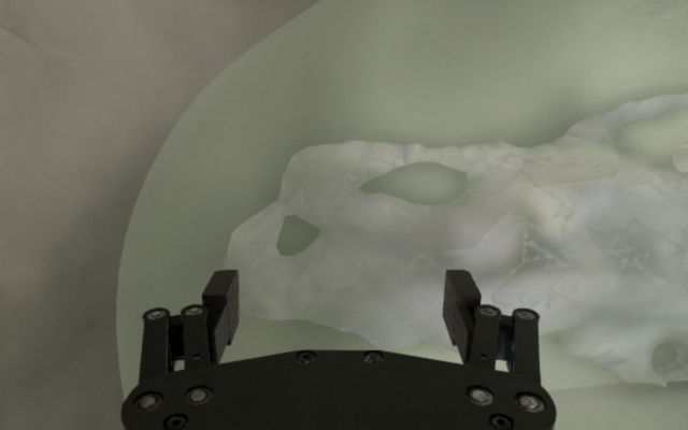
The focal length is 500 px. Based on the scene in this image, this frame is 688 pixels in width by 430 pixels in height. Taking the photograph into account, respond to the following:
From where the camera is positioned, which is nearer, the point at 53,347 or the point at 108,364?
the point at 53,347

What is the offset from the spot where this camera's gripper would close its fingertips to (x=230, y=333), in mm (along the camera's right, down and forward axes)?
(-35, 10, -12)

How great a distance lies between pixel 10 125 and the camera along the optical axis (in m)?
0.118

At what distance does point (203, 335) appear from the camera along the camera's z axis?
0.442ft

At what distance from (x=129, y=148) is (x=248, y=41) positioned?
0.053 meters

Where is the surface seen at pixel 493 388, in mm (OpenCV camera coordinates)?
(33, 38, 110)

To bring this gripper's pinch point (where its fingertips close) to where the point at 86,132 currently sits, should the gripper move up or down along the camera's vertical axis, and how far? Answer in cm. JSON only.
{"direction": "up", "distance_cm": 5.0}

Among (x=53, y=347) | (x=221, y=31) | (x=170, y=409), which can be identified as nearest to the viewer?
(x=170, y=409)

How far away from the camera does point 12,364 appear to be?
12.6 centimetres

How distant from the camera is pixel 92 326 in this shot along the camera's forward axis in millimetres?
155

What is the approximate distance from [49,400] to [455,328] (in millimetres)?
118

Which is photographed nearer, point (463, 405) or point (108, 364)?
point (463, 405)

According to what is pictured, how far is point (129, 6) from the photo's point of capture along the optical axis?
13.3 centimetres

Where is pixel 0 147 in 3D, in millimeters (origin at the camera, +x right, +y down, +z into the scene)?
(-79, -15, 116)

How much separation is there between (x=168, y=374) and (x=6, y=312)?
46 mm

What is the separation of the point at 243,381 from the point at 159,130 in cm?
9.0

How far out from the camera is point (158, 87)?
6.09 inches

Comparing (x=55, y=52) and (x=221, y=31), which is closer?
(x=55, y=52)

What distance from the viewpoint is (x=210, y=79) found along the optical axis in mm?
169

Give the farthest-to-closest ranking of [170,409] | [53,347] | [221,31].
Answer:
[221,31] > [53,347] > [170,409]

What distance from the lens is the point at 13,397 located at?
12.6 centimetres

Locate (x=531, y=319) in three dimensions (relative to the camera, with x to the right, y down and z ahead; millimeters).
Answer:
(53, 30, 142)

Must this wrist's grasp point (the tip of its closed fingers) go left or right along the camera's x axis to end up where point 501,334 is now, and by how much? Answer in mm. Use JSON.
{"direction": "right", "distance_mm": 46}

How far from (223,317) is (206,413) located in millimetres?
51

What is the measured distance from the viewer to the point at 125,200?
6.37 inches

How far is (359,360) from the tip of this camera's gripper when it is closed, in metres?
0.055

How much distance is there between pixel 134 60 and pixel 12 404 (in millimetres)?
95
